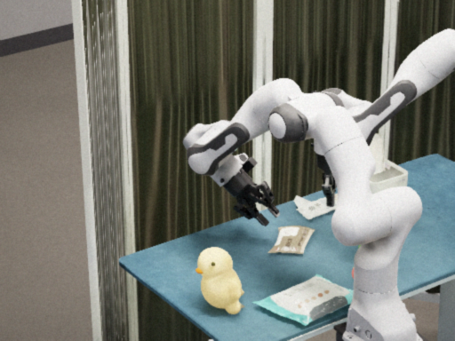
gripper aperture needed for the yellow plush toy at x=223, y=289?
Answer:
Roughly 0.10m
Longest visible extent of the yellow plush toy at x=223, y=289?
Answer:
Roughly 0.18m
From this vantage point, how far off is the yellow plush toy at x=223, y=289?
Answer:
Roughly 3.72m
